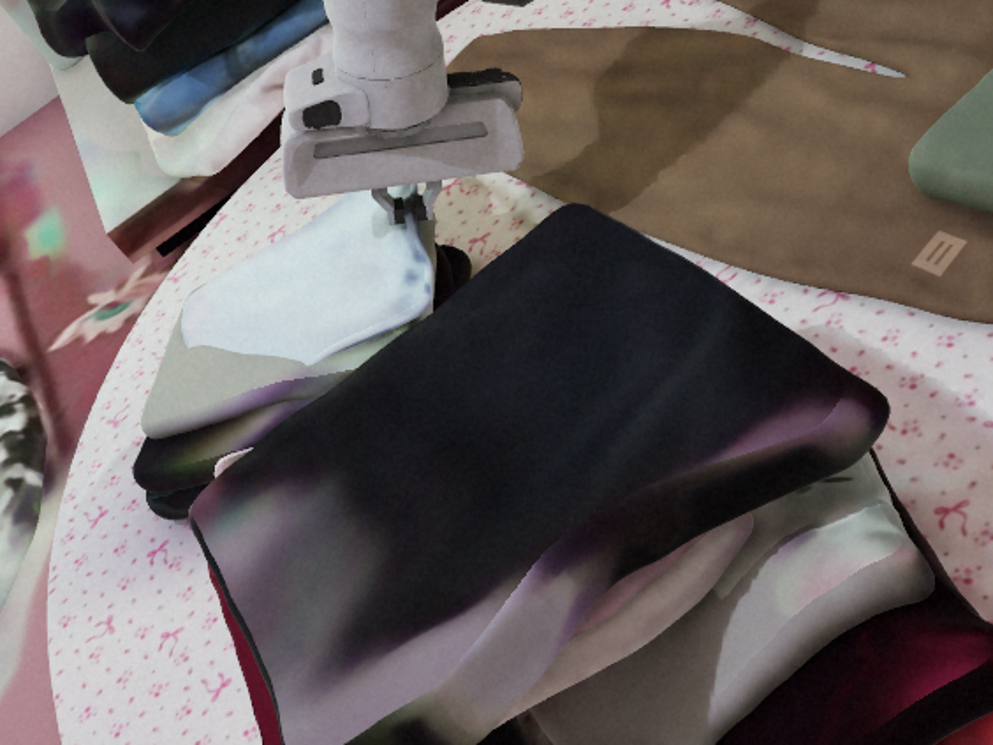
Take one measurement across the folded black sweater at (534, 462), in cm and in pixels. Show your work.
True size ≈ 35.1 cm
Opposite edges: (258, 667), (751, 302)
Size in the image = √((751 − 258)² + (667 − 302)²) = 613 px
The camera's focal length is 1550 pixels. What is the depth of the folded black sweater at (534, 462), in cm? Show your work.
Depth = focal length × true size ÷ size in the image = 1550 × 35.1 ÷ 613 = 88.8 cm
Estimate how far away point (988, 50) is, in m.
1.276
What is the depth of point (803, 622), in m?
0.865
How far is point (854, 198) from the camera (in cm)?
124.2
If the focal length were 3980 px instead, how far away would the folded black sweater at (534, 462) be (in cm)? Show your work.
Depth = focal length × true size ÷ size in the image = 3980 × 35.1 ÷ 613 = 227.9 cm
